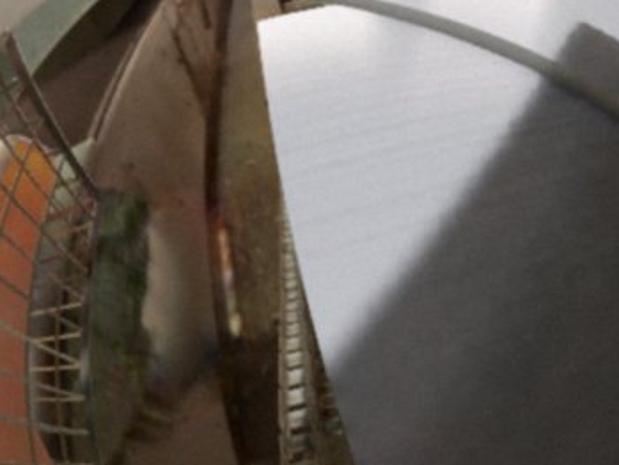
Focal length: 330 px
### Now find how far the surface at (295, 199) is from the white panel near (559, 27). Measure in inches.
Roughly 6.4in.

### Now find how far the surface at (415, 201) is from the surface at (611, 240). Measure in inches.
Roughly 2.4in.

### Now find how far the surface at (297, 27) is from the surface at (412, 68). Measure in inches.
Roughly 2.8in.

